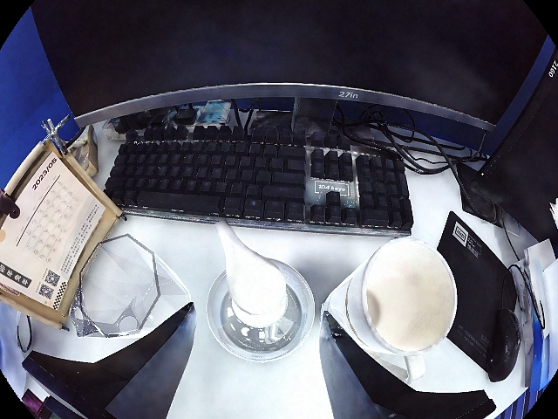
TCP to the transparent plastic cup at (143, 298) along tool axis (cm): 8.6
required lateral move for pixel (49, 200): left
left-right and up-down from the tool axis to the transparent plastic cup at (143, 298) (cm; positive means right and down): (-14.6, 8.1)
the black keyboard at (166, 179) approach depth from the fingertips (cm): 18.1
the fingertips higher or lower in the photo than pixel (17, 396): higher
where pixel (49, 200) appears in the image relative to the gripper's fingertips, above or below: above
